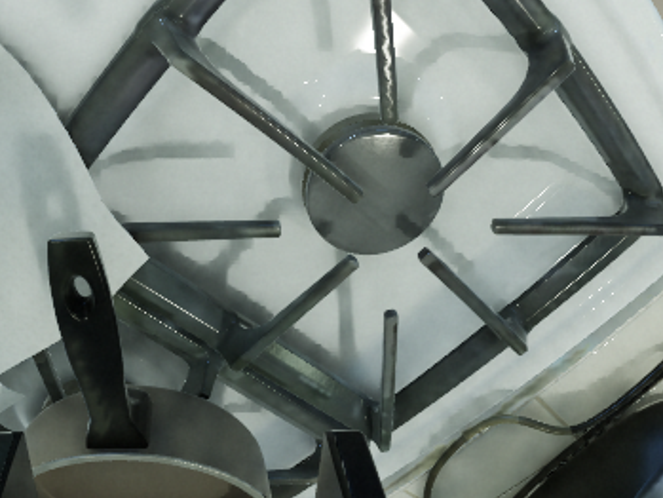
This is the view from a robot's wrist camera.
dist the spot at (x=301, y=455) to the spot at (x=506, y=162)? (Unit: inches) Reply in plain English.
Measured point to point, the spot at (x=301, y=455) and the spot at (x=506, y=162) are 8.9 in apart.
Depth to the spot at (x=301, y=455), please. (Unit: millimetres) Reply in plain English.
The depth of the spot at (x=301, y=455) is 409 mm.
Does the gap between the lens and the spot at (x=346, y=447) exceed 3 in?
Yes.
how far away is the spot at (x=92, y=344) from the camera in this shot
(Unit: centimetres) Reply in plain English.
Relative to the camera, the spot at (x=92, y=344) sits at a depth of 22.3 cm.
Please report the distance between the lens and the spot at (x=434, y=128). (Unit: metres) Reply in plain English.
The camera is separated from the spot at (x=434, y=128) by 0.312 m.
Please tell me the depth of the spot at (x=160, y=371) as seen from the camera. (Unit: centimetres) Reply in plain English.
The spot at (x=160, y=371) has a depth from the camera of 38.2 cm.
